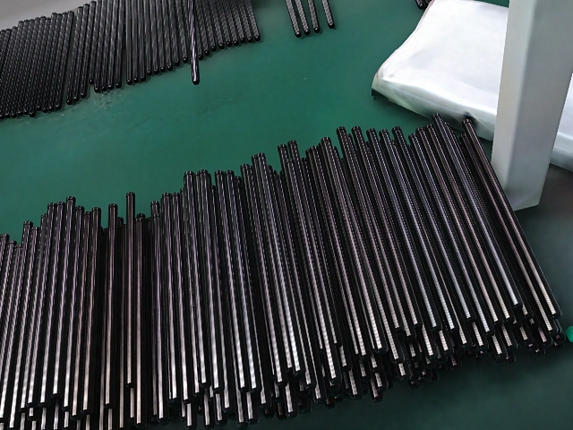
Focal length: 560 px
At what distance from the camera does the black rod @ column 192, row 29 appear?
It's roughly 571 millimetres from the lens.
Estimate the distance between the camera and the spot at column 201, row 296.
Its depth is about 387 millimetres.
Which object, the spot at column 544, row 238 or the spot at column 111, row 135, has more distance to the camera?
The spot at column 111, row 135 is the farther one.
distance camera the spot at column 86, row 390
It's about 390 millimetres away.
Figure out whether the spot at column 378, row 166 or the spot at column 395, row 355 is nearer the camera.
The spot at column 395, row 355 is the nearer one.
